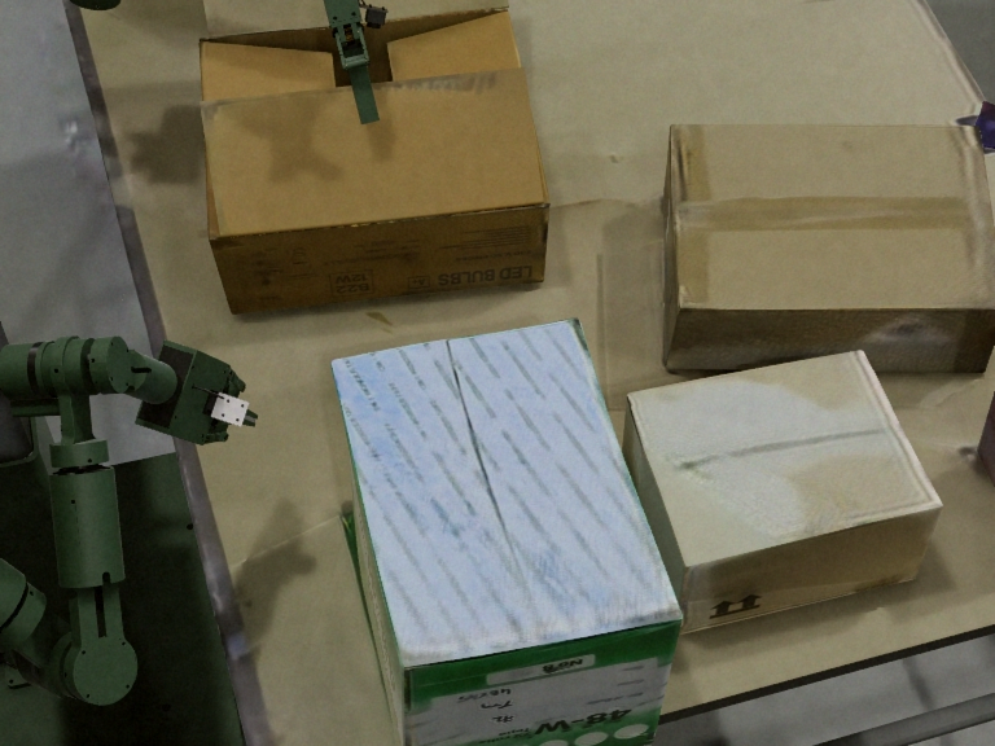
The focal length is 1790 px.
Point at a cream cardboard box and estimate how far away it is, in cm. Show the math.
Position in the image: (761, 468)
Endpoints: (756, 369), (811, 603)
Apparent span = sqrt((811 - 756)^2 + (603 - 369)^2) = 240 px
Actual span ≈ 28.0 cm
Distance from the camera = focal length * actual span / apparent span = 1790 * 28.0 / 240 = 208.8 cm
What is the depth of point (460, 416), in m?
1.898
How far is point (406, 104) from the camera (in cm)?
227.7
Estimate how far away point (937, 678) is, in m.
3.021
